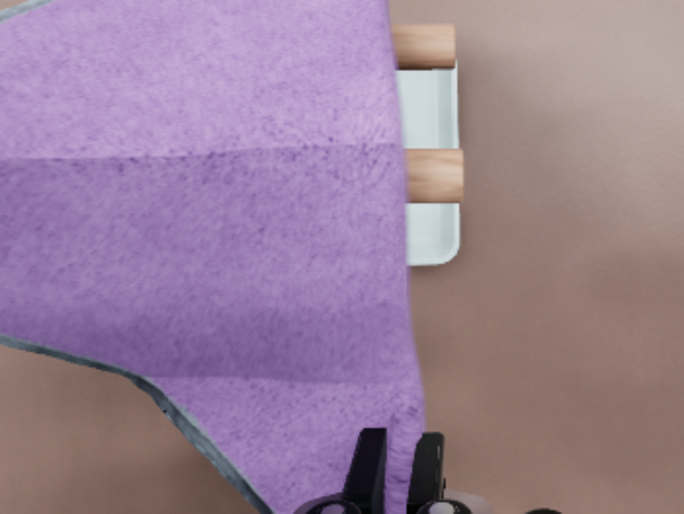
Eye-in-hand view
Is the purple towel located at column 245, row 96 more remote from the camera than pixel column 104, row 456? no
distance camera pixel column 460, row 411 27.0 cm
Is pixel column 561, row 243 less than 20 cm away from where the picture was taken? no
Is it more than 20 cm from the camera to pixel column 419, row 255? yes
Tell me whether pixel column 518, row 92 is closer to the camera than pixel column 155, row 427. yes
Pixel column 552, row 337: less than 40 cm from camera? yes
Between pixel column 419, row 255 and the purple towel located at column 245, row 96, what's the distance? 15.1 cm
